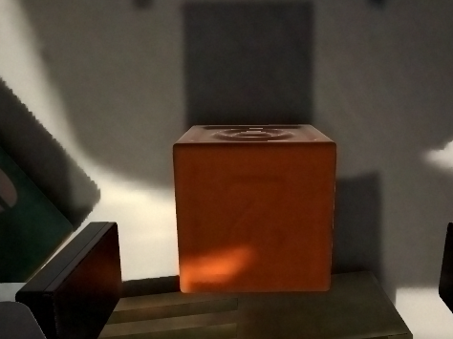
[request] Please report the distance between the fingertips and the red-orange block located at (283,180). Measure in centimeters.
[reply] 2.3
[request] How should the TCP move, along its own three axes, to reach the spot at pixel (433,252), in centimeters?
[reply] 8.1 right / 3.7 down / 7.3 forward
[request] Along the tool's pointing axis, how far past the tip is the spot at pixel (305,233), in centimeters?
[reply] 2.0
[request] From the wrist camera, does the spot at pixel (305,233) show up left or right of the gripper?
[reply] right
